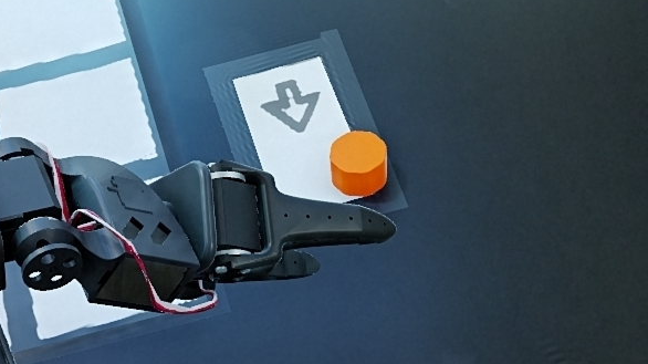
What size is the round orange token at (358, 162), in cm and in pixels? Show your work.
True size ≈ 3.5 cm
Edge pixels: (358, 131), (358, 196)
Apparent size = 196 - 131 = 65 px
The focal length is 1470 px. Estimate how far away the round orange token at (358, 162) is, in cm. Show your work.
Depth = focal length × true size / apparent size = 1470 × 3.5 / 65 = 79.2 cm
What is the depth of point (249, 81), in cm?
86.1
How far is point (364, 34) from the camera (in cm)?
87.3
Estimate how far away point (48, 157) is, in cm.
59.6
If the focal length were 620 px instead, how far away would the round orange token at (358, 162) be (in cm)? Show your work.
Depth = focal length × true size / apparent size = 620 × 3.5 / 65 = 33.4 cm
